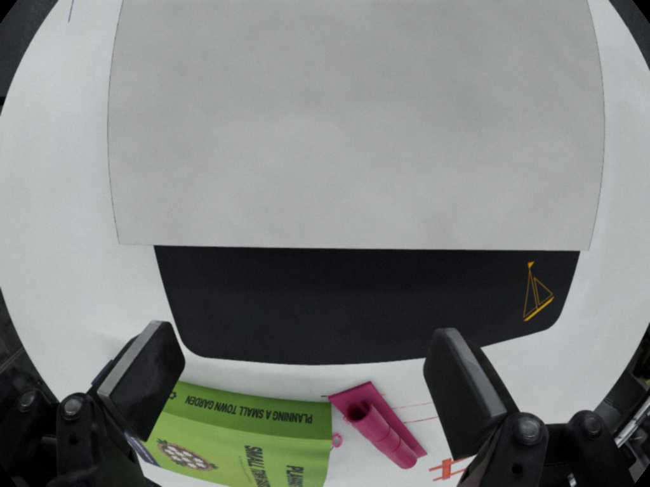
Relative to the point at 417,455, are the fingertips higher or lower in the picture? higher
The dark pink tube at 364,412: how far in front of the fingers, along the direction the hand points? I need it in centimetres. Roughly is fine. 8
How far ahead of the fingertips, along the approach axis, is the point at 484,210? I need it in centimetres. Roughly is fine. 1
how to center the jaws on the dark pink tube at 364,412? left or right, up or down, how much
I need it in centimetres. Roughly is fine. right 5, down 18
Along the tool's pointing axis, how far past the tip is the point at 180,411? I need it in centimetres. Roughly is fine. 5
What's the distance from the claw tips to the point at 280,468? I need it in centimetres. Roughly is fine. 22
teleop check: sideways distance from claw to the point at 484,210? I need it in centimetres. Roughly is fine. right 7
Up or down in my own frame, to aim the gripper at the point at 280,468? down
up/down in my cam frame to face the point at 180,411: down
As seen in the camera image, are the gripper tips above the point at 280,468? yes
